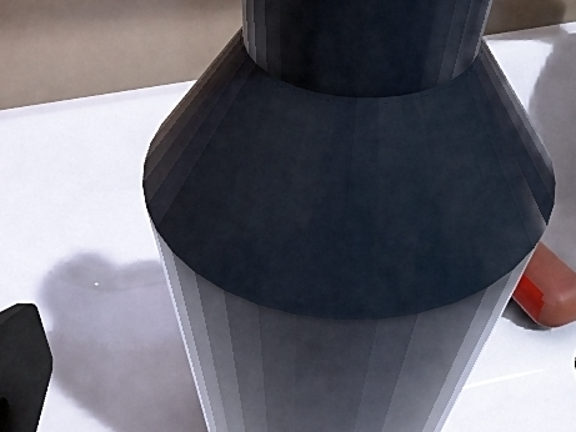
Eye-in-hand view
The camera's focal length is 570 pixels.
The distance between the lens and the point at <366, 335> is 3 inches.
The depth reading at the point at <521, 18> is 9 inches.
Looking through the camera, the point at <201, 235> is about 3 inches away.
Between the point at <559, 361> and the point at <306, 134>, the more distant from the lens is the point at <559, 361>.
